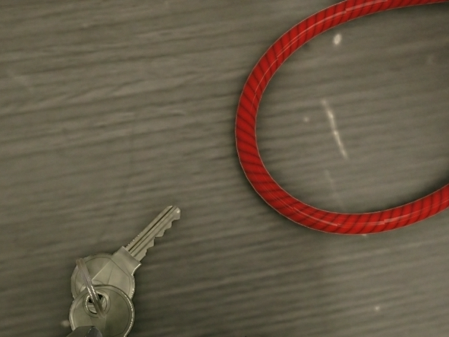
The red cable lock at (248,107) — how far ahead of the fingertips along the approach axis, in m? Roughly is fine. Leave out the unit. 0.05
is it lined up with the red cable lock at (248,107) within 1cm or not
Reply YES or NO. NO
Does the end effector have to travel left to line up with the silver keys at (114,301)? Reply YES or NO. YES
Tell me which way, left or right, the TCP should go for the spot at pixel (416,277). right
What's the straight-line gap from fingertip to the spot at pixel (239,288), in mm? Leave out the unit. 28
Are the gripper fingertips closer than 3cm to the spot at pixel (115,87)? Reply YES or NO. NO
